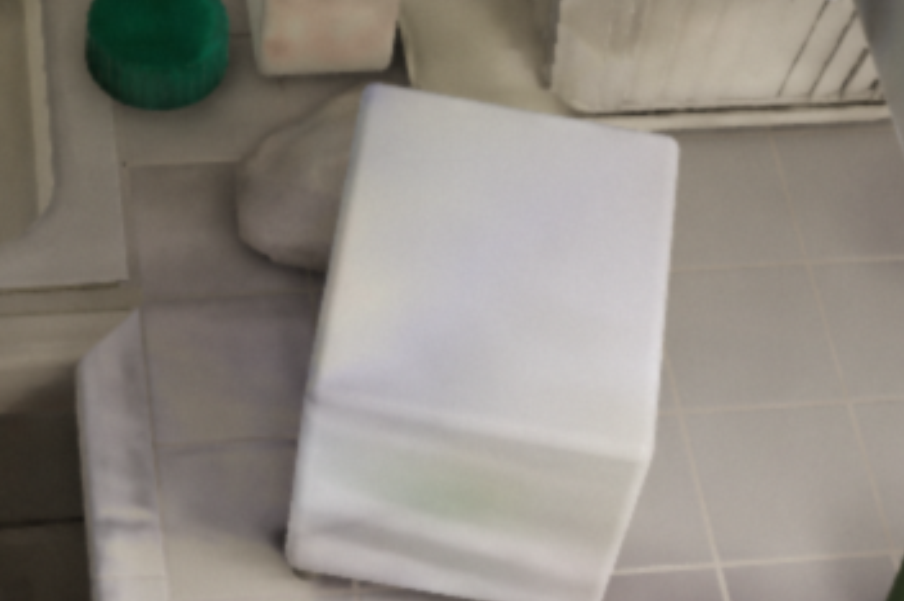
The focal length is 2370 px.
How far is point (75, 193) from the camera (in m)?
1.566
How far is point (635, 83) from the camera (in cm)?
160.5
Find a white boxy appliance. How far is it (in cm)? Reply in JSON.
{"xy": [509, 258], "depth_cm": 130.7}
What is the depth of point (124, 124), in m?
1.604
